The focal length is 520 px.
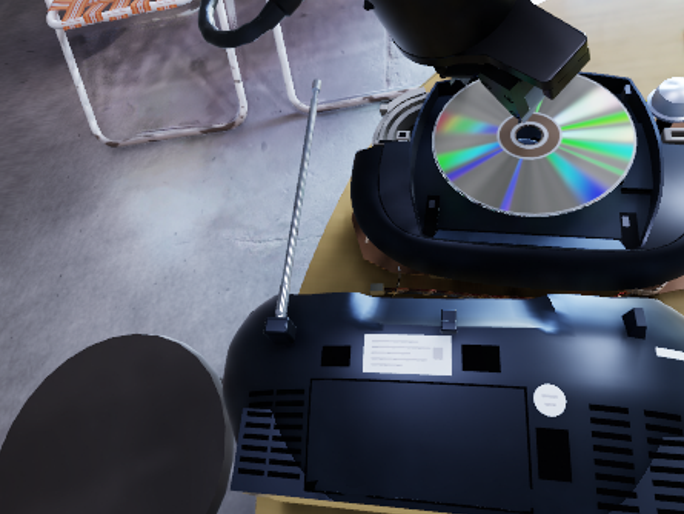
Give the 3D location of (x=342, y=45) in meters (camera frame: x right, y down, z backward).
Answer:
(-0.001, -0.687, -1.638)

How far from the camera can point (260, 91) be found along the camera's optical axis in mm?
1611

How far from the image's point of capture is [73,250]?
4.771 ft

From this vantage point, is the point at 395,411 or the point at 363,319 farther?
the point at 363,319

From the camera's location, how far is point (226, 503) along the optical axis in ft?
3.478

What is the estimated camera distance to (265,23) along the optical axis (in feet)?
0.641

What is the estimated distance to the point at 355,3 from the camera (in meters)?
1.724

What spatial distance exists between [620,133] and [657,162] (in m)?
0.029

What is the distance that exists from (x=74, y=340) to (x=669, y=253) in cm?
135.3

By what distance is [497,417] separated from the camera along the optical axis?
9.63 inches

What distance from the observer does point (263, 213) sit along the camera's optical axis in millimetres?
1383

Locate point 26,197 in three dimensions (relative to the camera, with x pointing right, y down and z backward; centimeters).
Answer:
(-99.2, -18.7, -159.3)

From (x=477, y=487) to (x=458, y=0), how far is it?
21.2 cm

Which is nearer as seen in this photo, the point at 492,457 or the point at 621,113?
the point at 492,457

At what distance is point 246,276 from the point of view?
1.300m

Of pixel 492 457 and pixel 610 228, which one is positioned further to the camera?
pixel 610 228

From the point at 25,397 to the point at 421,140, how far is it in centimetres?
129.2

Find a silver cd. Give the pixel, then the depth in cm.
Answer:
(521, 182), 30.8 cm
